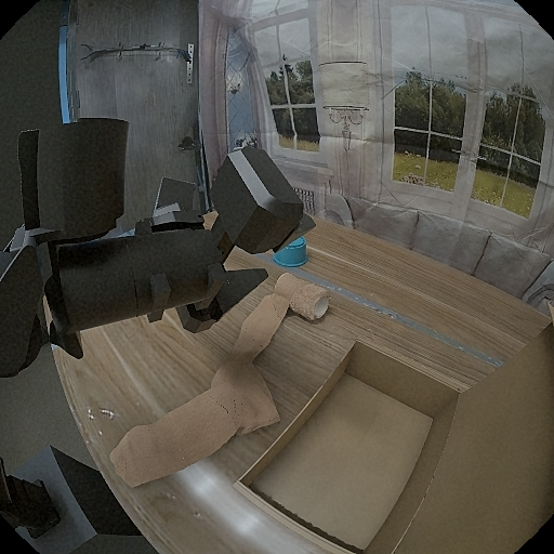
[request] Quick one: the point at <342, 4> nearer the lens than the tan bandage wrap @ <160, 453>? (Y/N)
[reply] N.
[request] How far away does the point at <76, 276> sit from the point where this was shot? Roughly is fine. Answer in a sentence.
[reply] The range from the camera to the point at <76, 276> is 11 centimeters.
[request] Which is at less depth: the point at <100, 165> or the point at <334, 436>? Answer in a sentence.
[reply] Of the point at <334, 436> and the point at <100, 165>, the one nearer the lens is the point at <100, 165>.
